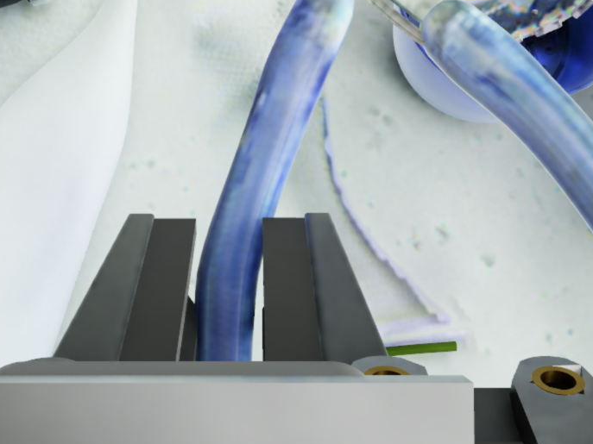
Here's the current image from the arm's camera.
the camera and the white flat tapered slab at <27, 186> less than 10 centimeters apart?
Nope.
Let me know the depth of the point at <145, 238>. In cm, please. Just the number.
15.6
what depth is the point at <535, 260> at
In cm, please. Just the number.
28.5
Find the real distance, not the image one, between the point at <103, 242> and the white flat tapered slab at <27, 186>. In cm, please. Just the number.
2.8
Is the gap between the camera and the point at <115, 34> smaller than 70 centimeters?
Yep.
